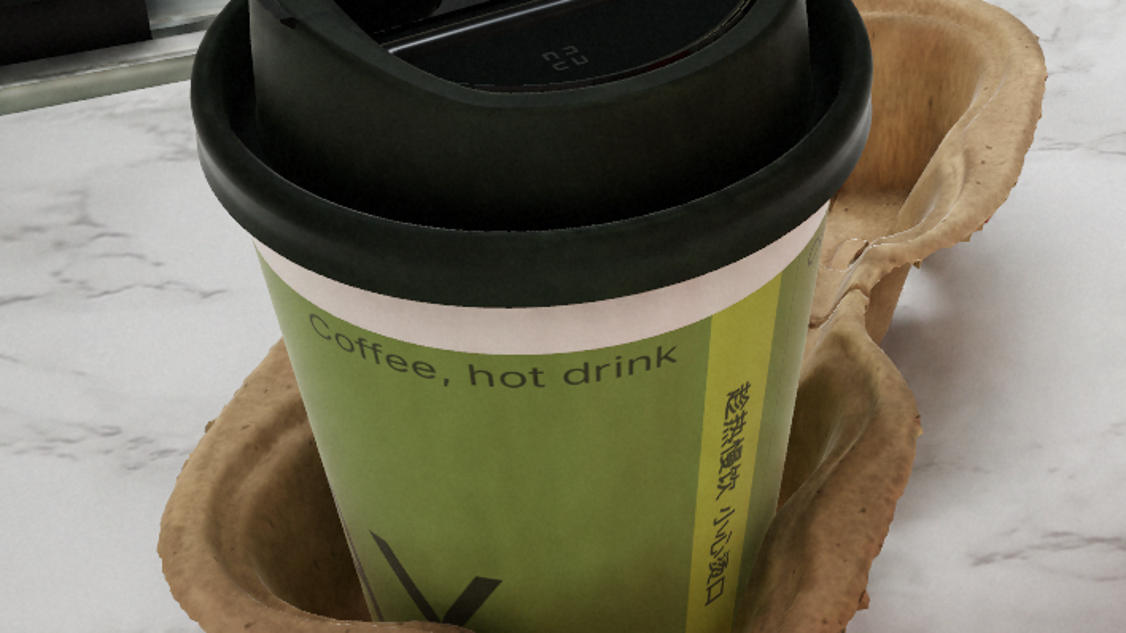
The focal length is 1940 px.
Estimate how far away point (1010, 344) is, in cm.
39.0
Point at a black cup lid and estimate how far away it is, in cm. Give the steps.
Location: (506, 38)
Opposite edges: (191, 77), (872, 77)
Apparent size = 872 - 191 = 681 px
Actual size ~ 8.8 cm
Distance from the camera = focal length * actual size / apparent size = 1940 * 8.8 / 681 = 25.1 cm
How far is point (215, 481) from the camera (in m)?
0.293
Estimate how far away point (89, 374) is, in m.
0.380
